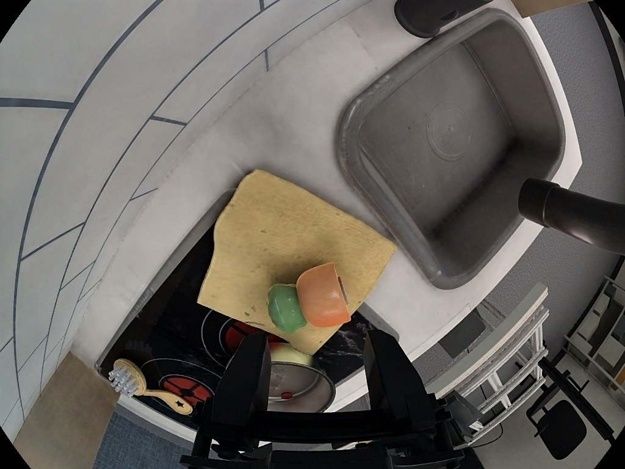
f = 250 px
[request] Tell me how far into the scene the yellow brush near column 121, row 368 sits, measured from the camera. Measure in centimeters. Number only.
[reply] 16.8
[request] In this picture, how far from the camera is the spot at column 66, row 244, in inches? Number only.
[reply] 2.6
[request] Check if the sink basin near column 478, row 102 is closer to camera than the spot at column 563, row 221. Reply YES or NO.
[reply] NO
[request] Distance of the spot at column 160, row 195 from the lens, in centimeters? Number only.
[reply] 14.1
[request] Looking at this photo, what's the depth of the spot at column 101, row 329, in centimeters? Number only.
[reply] 16.8
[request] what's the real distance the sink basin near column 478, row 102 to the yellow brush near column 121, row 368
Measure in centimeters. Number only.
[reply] 45.6
